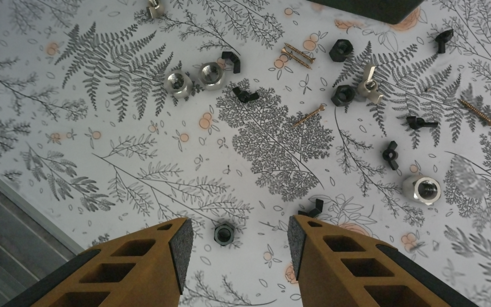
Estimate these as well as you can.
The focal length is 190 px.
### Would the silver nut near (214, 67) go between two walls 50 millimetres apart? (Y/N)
Y

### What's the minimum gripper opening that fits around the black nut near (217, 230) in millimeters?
18

